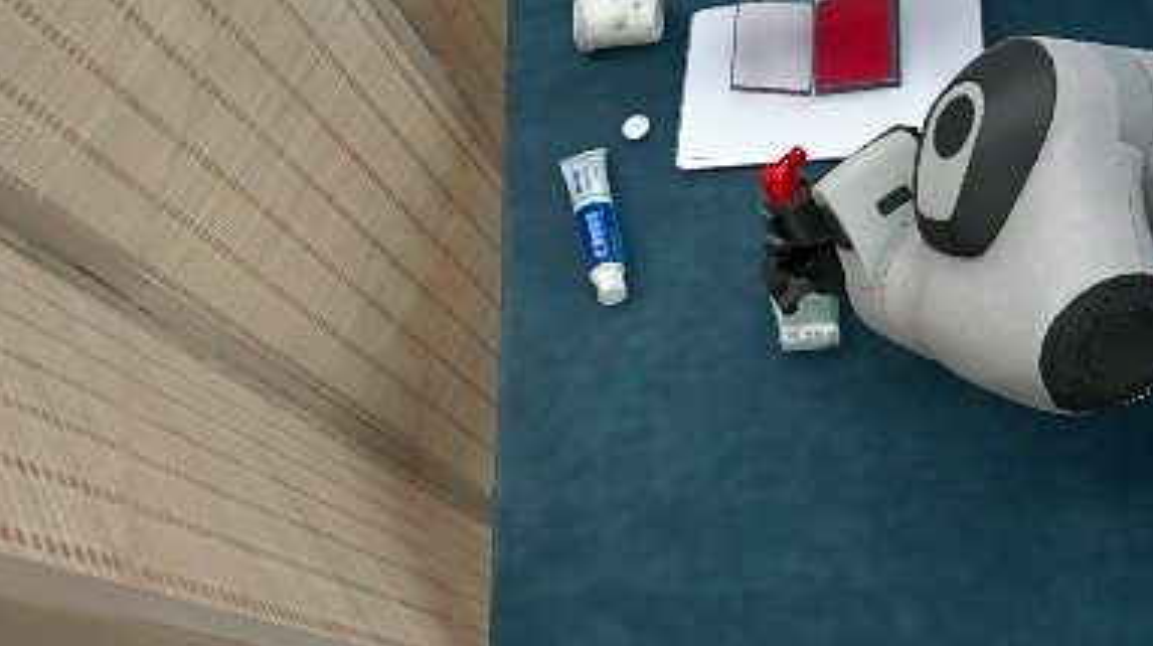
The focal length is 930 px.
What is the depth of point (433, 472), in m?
1.467
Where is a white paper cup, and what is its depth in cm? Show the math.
Position in the image: (632, 28)
Opposite edges: (583, 19), (663, 19)
Size in pixels = 663 - 583 = 80 px
Real size ≈ 9.4 cm
Distance from the camera = focal length * real size / size in pixels = 930 * 9.4 / 80 = 109.3 cm
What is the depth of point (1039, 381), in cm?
42.1
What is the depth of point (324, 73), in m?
1.085
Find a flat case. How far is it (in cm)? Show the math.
Position in the image: (777, 49)
Opposite edges: (733, 47), (899, 40)
Size in pixels = sqrt((899 - 733)^2 + (47 - 40)^2) = 166 px
Real size ≈ 16.0 cm
Distance from the camera = focal length * real size / size in pixels = 930 * 16.0 / 166 = 89.6 cm
